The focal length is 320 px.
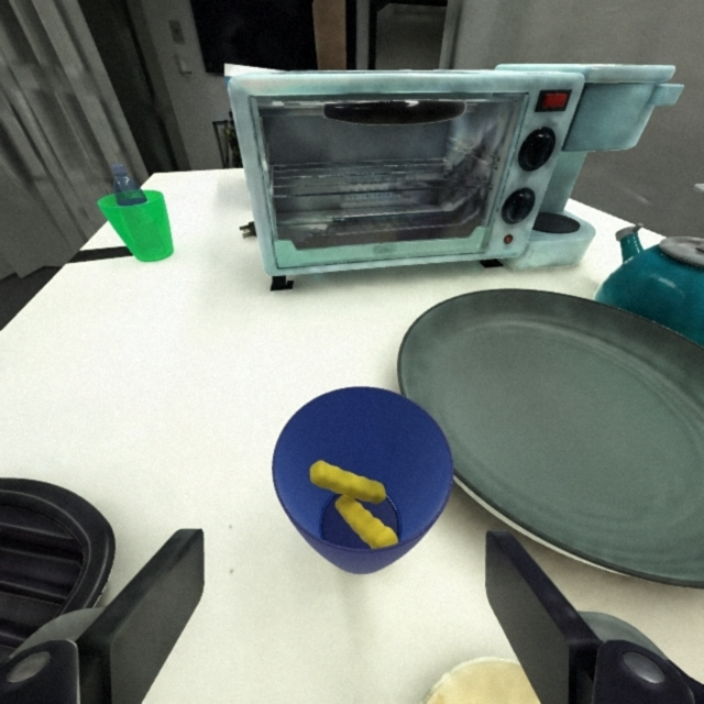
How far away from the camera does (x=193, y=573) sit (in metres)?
0.09

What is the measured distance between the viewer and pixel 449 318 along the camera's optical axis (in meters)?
0.32

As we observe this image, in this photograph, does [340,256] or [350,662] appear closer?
[350,662]

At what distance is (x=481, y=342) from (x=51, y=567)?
34.3 centimetres

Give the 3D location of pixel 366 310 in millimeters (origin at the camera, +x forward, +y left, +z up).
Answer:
(365, -17, 47)

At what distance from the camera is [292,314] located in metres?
0.36

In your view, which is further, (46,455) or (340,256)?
(340,256)

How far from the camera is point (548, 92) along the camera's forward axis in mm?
294

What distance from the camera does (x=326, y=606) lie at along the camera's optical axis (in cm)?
16.4

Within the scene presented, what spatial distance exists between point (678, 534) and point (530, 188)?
0.33 m

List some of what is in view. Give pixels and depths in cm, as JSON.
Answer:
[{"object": "kettle lid", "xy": [694, 256], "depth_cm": 28.3}, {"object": "toy fry", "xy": [353, 510], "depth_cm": 17.4}, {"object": "light blue toaster oven", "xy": [537, 127], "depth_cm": 31.3}, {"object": "green cup", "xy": [140, 239], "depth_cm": 43.1}, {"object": "water bottle", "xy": [128, 194], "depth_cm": 41.1}]

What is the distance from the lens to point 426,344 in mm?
295

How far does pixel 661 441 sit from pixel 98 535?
354mm

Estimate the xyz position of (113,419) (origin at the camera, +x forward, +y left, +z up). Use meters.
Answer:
(0.253, 0.188, -0.053)

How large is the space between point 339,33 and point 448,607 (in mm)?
789

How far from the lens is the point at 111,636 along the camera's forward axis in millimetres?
61

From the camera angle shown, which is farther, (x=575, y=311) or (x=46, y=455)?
(x=575, y=311)

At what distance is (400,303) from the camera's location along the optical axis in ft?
1.24
